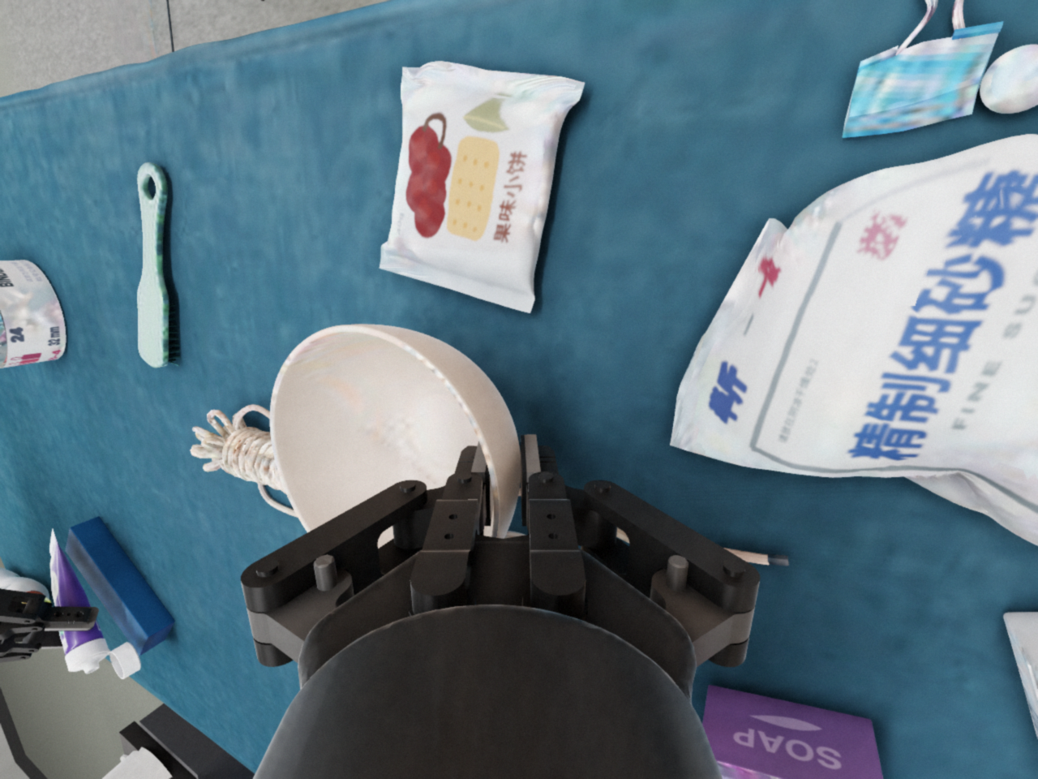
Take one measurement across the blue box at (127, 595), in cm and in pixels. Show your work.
Physical size ≈ 16.6 cm
Edges: (77, 525), (160, 642)
Size in pixels = √((160 - 77)² + (642 - 525)²) = 143 px
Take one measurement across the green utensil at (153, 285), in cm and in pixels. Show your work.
Physical size ≈ 15.5 cm
Edges: (144, 163), (160, 366)
Size in pixels = √((160 - 144)² + (366 - 163)²) = 204 px
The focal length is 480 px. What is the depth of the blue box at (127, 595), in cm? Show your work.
Depth = focal length · physical size / size in pixels = 480 · 16.6 / 143 = 55.7 cm
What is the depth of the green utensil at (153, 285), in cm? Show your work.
Depth = focal length · physical size / size in pixels = 480 · 15.5 / 204 = 36.5 cm
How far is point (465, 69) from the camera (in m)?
0.219
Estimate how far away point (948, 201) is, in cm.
13.7
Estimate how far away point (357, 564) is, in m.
0.135
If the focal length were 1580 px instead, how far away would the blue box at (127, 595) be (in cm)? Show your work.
Depth = focal length · physical size / size in pixels = 1580 · 16.6 / 143 = 183.4 cm
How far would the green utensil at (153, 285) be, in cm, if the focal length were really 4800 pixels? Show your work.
Depth = focal length · physical size / size in pixels = 4800 · 15.5 / 204 = 364.7 cm
